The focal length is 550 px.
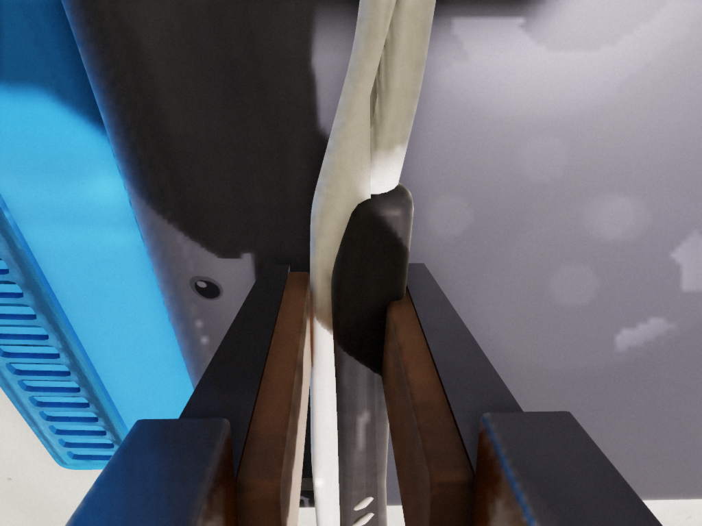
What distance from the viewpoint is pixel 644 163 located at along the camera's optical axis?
91 millimetres

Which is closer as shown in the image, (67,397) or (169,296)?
(169,296)

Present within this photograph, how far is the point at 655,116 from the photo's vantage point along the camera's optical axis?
8.5cm

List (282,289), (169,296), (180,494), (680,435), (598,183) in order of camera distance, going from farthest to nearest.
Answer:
(680,435), (169,296), (598,183), (282,289), (180,494)

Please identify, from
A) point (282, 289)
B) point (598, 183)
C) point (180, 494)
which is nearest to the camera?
point (180, 494)

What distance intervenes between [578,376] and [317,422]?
0.070 m

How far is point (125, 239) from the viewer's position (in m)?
0.126

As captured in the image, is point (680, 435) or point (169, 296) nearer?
point (169, 296)

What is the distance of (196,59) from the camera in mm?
78

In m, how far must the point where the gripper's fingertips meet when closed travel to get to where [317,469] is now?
0.038

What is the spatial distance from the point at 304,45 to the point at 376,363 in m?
0.046

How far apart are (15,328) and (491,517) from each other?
0.148m

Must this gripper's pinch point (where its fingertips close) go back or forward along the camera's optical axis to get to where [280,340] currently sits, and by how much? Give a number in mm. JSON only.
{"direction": "back", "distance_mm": 25}

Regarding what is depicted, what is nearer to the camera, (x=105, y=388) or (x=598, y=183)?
(x=598, y=183)

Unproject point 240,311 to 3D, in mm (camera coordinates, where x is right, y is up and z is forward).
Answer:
(-13, -6, 65)

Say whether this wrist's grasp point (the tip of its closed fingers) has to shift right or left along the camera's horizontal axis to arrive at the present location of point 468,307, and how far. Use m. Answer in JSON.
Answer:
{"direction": "right", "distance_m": 0.025}

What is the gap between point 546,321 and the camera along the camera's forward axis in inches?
4.59

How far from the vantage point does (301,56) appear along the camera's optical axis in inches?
3.07

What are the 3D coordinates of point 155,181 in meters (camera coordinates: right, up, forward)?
(-0.033, 0.014, 0.093)

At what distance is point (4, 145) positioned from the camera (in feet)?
0.357

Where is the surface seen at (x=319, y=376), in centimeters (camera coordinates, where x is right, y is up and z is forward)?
(-0.5, -1.7, 8.4)

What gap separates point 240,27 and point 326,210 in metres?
0.032

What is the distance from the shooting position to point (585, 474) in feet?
0.100

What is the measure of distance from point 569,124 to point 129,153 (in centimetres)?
7.1

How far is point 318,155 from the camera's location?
89mm

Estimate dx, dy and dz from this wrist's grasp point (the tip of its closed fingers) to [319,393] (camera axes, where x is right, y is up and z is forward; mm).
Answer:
(-4, -13, 3)
